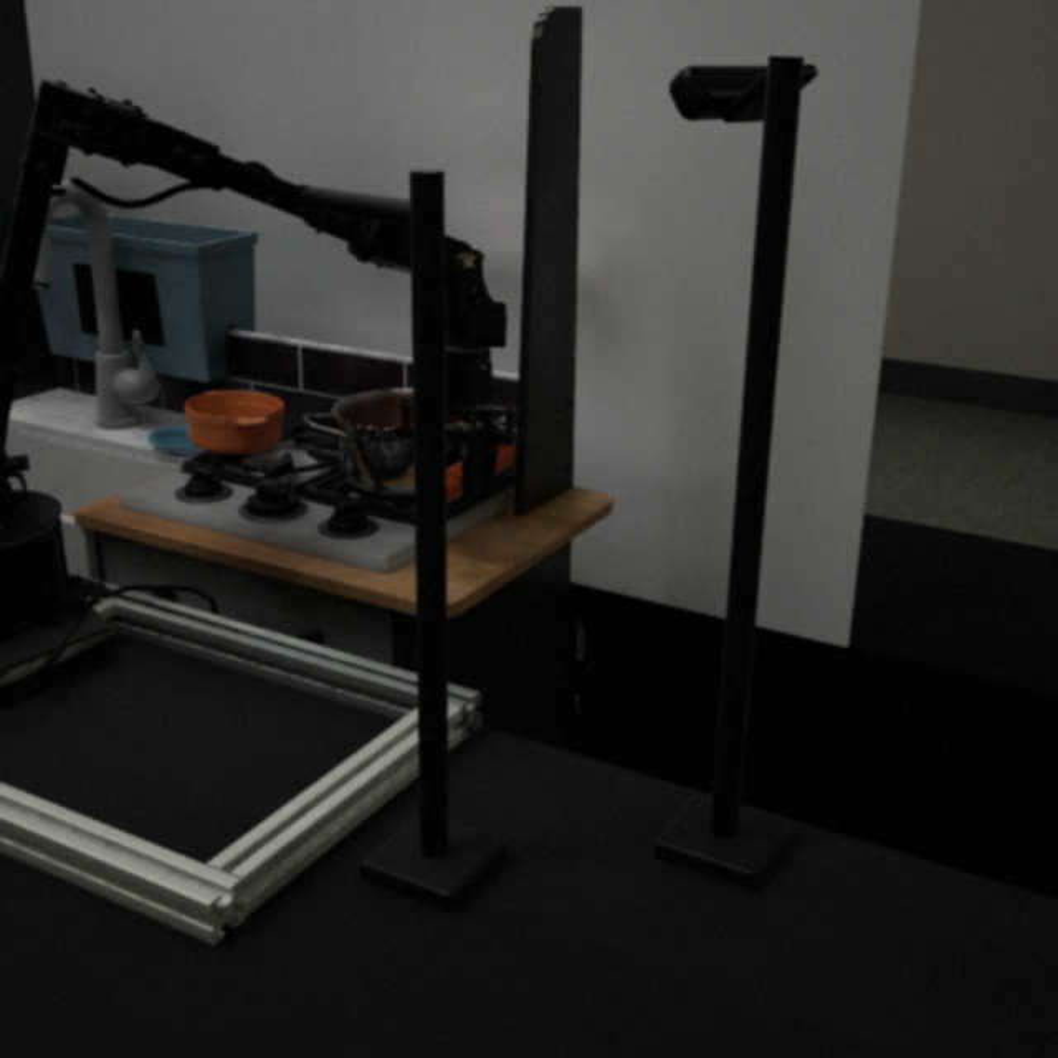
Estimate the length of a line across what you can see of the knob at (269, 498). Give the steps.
Actual size ≈ 4.4 cm
Opposite edges: (247, 498), (299, 498)
Size in the image = 299 - 247 = 52 px
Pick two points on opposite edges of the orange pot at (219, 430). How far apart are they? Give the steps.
Actual size ≈ 8.3 cm
Opposite edges: (188, 422), (280, 422)
Size in the image = 280 - 188 = 92 px
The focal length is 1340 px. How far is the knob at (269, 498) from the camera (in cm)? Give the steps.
Distance from the camera = focal length · actual size / size in the image = 1340 · 4.4 / 52 = 113.4 cm
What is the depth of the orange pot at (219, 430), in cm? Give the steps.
Distance from the camera = focal length · actual size / size in the image = 1340 · 8.3 / 92 = 120.9 cm
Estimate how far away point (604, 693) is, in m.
1.541
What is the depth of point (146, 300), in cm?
138.5
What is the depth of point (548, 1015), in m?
0.635
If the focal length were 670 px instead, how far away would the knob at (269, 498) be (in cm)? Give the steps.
Distance from the camera = focal length · actual size / size in the image = 670 · 4.4 / 52 = 56.7 cm
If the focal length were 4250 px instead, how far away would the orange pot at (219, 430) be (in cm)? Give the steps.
Distance from the camera = focal length · actual size / size in the image = 4250 · 8.3 / 92 = 383.4 cm
